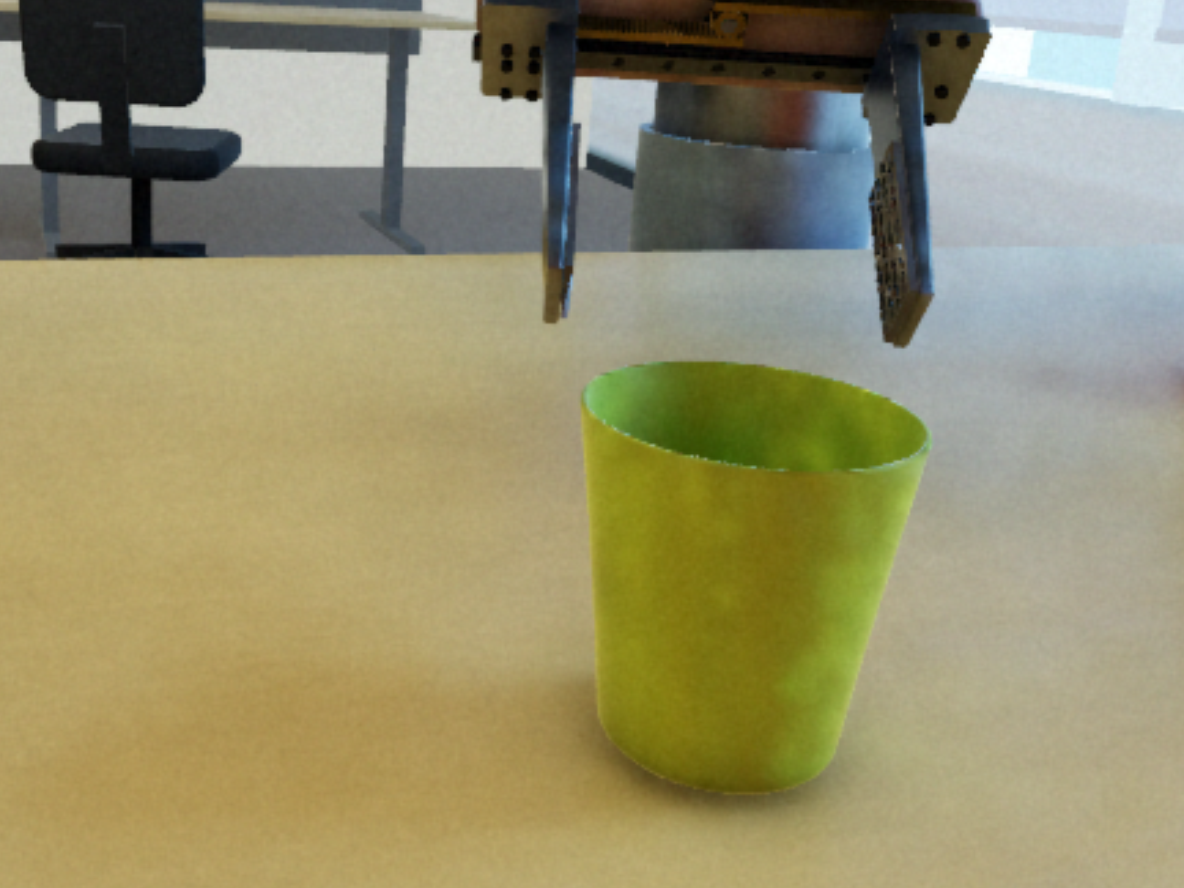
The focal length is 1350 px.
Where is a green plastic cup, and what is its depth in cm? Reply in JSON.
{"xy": [785, 481], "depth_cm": 26.1}
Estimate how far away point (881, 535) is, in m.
0.275
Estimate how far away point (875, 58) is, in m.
0.392
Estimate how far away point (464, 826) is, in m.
0.278
